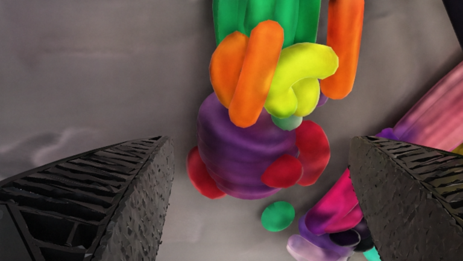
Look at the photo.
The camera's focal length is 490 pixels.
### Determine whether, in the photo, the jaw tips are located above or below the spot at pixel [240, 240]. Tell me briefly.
The jaw tips appear above the spot at pixel [240, 240] in the photo.

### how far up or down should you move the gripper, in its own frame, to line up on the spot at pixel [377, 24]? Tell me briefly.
It's 1.1 in up.

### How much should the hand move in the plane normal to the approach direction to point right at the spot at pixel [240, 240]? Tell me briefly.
Move the gripper 0.2 in left and 2.5 in down.

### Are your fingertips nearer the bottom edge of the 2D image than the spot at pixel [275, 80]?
Yes.

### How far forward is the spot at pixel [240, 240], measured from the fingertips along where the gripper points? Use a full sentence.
For the fingertips to be even with the spot at pixel [240, 240], the arm must advance 1.8 in.

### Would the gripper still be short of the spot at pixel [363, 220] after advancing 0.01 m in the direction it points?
Yes

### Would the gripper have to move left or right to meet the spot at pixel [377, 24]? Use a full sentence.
With the gripper as reference, the spot at pixel [377, 24] sits to the right.

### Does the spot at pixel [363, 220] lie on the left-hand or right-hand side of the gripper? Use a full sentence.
Measured against the claw, the spot at pixel [363, 220] lies right.

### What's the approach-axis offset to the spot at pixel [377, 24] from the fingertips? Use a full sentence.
Moving straight along its axis, the tool tip reaches the level of the spot at pixel [377, 24] after 1.0 in.

